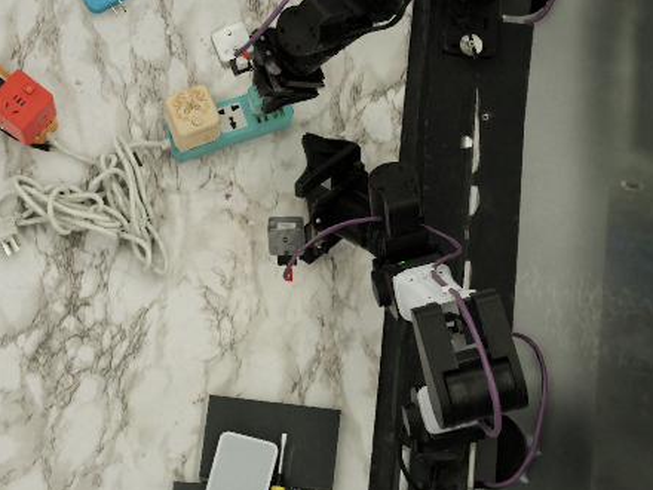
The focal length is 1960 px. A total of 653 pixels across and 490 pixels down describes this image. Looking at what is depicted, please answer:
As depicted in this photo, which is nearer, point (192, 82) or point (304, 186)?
point (304, 186)

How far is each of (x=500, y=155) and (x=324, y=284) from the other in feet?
0.923

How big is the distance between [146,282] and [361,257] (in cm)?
26.9

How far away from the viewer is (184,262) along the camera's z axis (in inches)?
95.88

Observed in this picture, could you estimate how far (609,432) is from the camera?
2391 mm

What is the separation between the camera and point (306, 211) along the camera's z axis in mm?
2460

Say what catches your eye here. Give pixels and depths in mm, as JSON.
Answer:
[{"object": "red cube socket", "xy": [34, 106], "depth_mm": 2392}, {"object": "coiled white cable", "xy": [61, 219], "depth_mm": 2406}]

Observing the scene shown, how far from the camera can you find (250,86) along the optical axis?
239.6 centimetres

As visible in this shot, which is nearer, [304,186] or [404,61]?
[304,186]

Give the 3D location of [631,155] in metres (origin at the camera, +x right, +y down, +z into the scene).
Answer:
(0.384, -0.113, 2.497)

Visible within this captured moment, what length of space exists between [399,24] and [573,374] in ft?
1.655

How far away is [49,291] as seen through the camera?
95.19 inches

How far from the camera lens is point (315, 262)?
244.1 cm

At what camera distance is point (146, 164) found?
8.052 feet

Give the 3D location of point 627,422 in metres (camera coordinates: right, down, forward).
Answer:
(0.362, 0.214, 2.396)

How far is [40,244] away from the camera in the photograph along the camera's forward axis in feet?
7.990

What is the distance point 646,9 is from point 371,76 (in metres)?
0.368

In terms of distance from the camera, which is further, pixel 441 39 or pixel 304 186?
pixel 441 39
